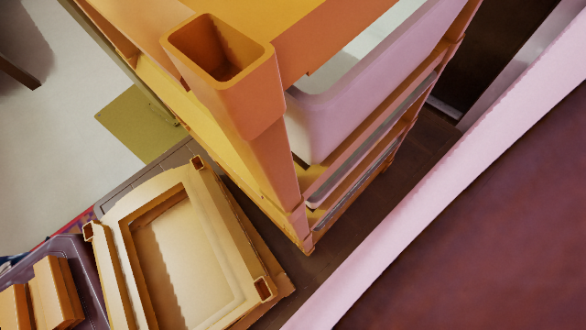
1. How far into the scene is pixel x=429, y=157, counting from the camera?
58.0 centimeters.
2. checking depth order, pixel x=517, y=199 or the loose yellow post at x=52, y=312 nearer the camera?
Pixel x=517, y=199.
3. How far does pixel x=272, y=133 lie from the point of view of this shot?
10.3 centimeters.
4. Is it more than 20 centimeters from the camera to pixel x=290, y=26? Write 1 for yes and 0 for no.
0
